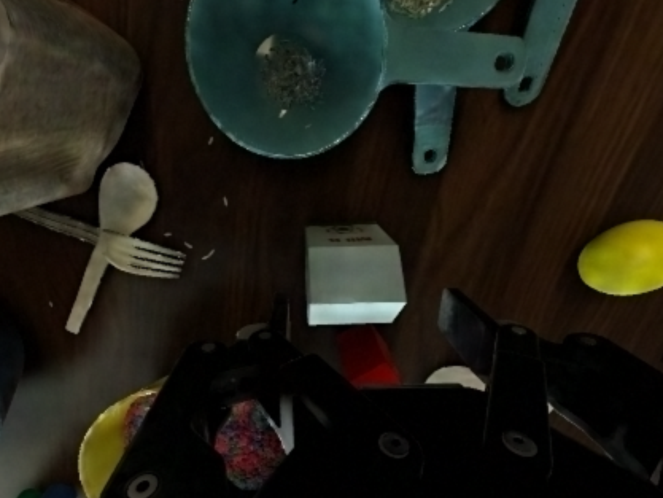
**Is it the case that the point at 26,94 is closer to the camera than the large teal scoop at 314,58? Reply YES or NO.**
YES

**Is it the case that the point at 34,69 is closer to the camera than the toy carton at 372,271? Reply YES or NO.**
YES

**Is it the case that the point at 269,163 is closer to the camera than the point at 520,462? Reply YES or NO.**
NO

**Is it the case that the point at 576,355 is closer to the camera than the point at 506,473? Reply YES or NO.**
NO

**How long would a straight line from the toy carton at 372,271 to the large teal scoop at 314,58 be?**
13.1 centimeters

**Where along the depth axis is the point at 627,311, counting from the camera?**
29.4 centimeters

